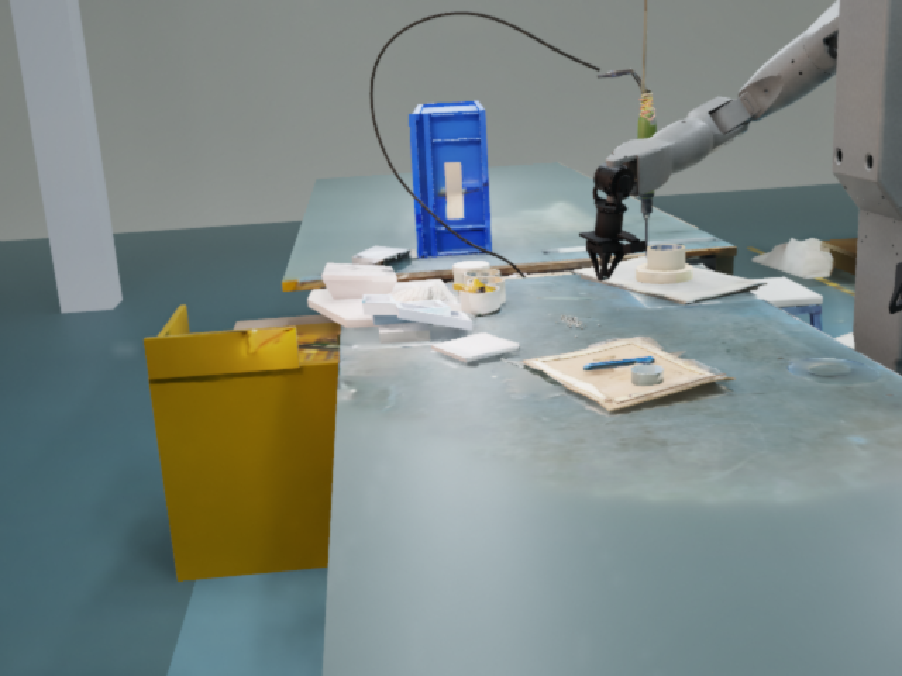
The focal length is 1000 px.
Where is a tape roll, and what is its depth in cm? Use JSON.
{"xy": [668, 258], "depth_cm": 228.1}
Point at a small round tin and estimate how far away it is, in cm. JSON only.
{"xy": [637, 379], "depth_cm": 162.8}
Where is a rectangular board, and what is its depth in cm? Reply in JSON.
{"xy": [687, 373], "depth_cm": 167.8}
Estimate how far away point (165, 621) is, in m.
2.51
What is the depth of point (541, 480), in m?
1.31
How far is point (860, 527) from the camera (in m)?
1.14
